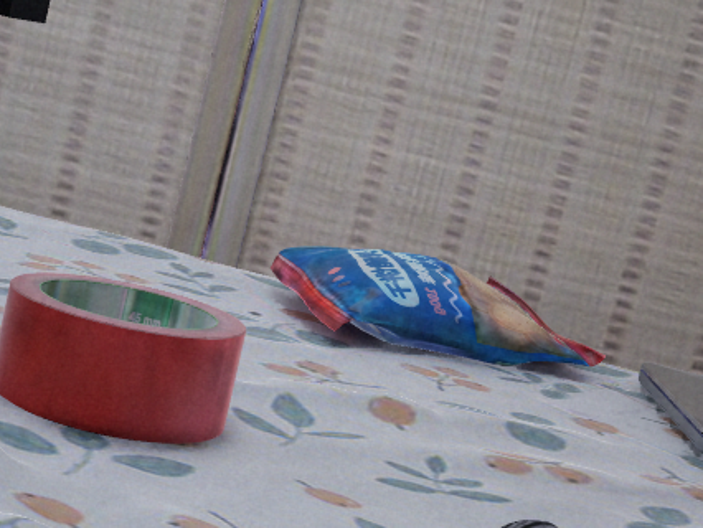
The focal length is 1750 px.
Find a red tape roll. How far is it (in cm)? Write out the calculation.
Position in the image: (119, 363)
Endpoints: (0, 334), (234, 384)
Apparent size = sqrt((234 - 0)**2 + (384 - 334)**2) = 239 px
Actual size ~ 9.7 cm
Distance = focal length * actual size / apparent size = 1750 * 9.7 / 239 = 71.0 cm
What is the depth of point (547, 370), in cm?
105.9
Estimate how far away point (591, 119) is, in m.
1.25
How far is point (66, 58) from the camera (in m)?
1.25
